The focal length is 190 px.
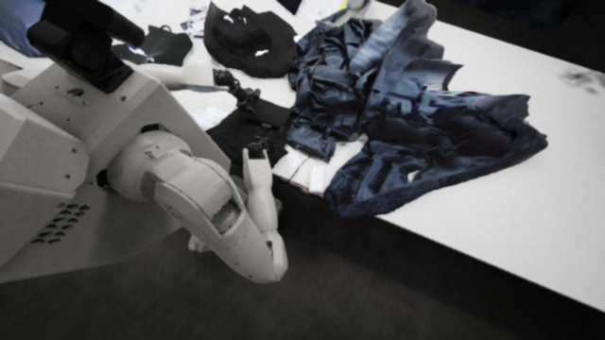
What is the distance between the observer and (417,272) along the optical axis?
1.616 m

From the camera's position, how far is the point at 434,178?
3.420 feet

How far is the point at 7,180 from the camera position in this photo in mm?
209

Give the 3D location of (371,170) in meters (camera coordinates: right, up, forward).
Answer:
(0.374, -0.003, 1.041)

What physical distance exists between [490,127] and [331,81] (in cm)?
93.8

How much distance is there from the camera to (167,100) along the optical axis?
0.375m

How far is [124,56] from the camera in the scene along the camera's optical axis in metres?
1.223

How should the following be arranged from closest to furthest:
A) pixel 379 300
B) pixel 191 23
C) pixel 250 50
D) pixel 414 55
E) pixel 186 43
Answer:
pixel 414 55 → pixel 250 50 → pixel 186 43 → pixel 191 23 → pixel 379 300

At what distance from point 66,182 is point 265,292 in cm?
158.3

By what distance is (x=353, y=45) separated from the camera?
1080mm

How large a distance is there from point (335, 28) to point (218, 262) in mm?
1889

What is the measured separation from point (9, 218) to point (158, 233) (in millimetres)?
358

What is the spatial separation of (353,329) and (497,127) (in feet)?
5.517

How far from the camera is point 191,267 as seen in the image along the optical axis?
61.28 inches

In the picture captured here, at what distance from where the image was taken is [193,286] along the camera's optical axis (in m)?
1.515

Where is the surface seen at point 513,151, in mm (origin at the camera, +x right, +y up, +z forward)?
(1181, 103, 1067)

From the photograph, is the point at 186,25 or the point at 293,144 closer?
the point at 293,144

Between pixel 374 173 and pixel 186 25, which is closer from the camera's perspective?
pixel 374 173

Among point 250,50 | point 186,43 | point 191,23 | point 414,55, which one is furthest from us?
point 191,23

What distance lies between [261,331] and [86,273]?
1460 millimetres

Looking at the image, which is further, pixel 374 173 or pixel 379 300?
pixel 379 300

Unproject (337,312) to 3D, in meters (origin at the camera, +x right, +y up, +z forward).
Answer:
(0.279, -1.120, 1.502)

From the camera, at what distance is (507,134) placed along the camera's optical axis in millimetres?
1082
